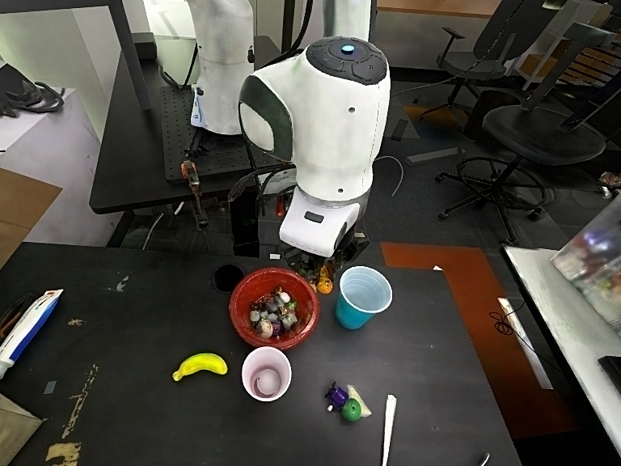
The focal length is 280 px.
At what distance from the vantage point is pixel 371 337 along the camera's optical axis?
1.992 feet

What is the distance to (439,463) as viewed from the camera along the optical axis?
490mm

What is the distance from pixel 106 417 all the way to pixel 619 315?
3.816ft

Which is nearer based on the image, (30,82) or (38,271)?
(38,271)

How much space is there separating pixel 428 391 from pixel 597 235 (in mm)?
652

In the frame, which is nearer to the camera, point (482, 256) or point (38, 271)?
point (38, 271)

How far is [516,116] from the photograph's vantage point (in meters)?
1.772

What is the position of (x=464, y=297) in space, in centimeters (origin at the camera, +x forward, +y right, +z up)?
(161.8, 78.5, -33.8)

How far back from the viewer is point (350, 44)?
0.250 m

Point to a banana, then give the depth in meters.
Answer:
(203,360), 0.490 meters

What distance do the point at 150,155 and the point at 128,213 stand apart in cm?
118.3

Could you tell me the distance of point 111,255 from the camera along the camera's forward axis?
0.623 m

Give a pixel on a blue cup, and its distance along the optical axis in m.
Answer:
[364, 291], 0.613 m

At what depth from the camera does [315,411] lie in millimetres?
501

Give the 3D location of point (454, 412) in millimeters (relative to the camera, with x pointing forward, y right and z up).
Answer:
(545, 249, -318)

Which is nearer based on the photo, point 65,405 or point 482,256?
point 65,405

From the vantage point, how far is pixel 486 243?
1910 mm

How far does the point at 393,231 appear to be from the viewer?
1.861 metres

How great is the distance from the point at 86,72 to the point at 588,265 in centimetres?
180.1

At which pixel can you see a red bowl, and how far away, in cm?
[241, 322], 52.7 cm
